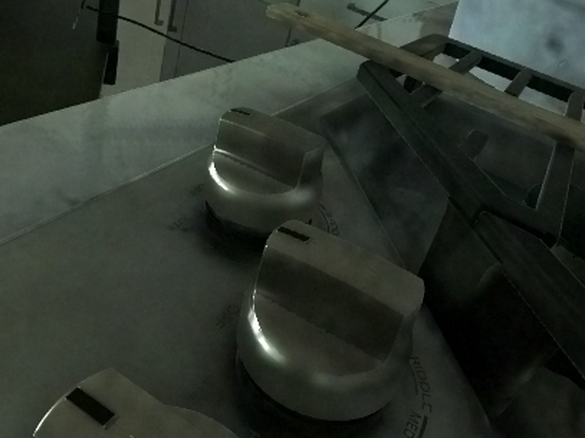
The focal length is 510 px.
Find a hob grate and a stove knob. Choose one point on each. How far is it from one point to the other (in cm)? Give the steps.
Hob grate: at (456, 282), depth ≈ 17.6 cm
Stove knob: at (375, 300), depth ≈ 10.9 cm
Difference in the image plane ≈ 4.4 cm
Depth difference = 17.6 - 10.9 = 6.7 cm
Distance = √(difference in the image plane² + depth difference²) = √(4.4² + 6.7²) = 8.0 cm
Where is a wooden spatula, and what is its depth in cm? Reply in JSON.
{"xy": [334, 33], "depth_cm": 29.0}
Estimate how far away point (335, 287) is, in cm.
11.3
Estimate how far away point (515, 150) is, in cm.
36.2
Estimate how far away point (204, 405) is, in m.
0.122
